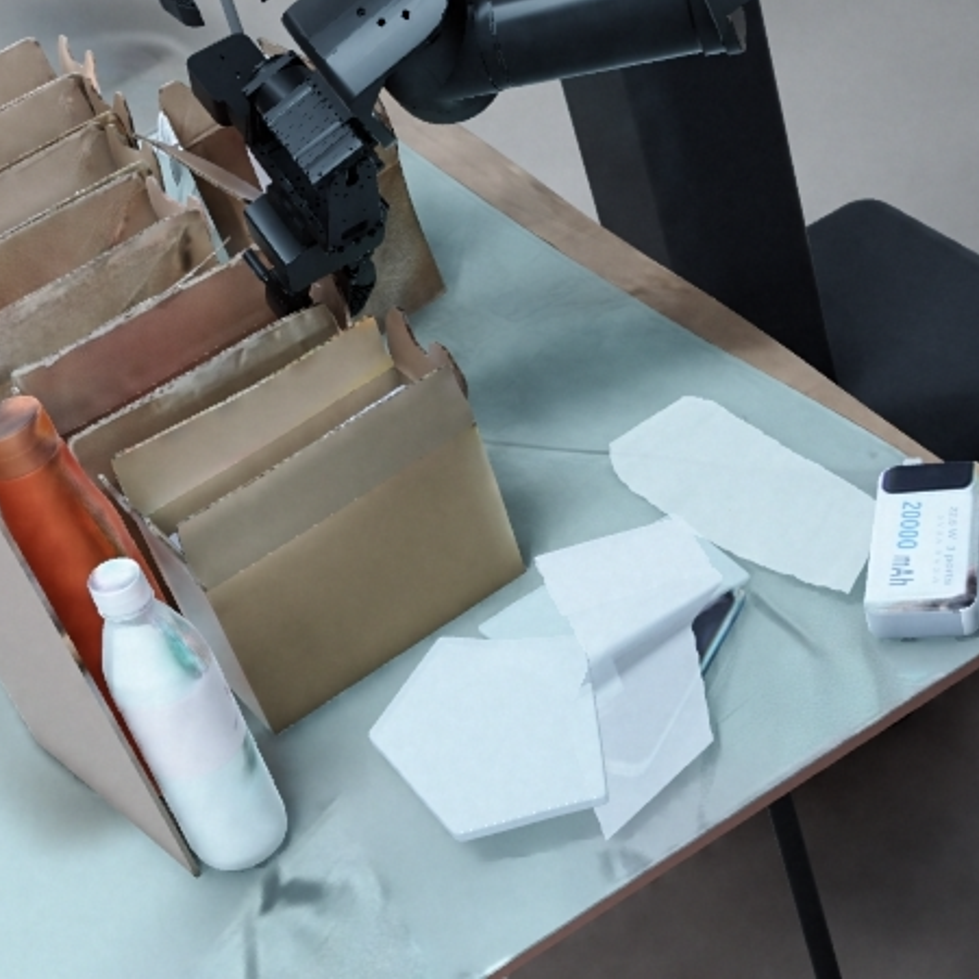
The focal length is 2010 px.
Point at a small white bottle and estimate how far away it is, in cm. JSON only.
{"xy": [214, 756], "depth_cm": 121.6}
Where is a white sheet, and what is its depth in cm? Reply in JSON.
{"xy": [782, 494], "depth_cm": 141.7}
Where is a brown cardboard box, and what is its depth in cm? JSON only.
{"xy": [14, 125], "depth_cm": 180.3}
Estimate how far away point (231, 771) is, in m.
1.23
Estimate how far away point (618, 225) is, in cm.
185.1
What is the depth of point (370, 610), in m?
1.36
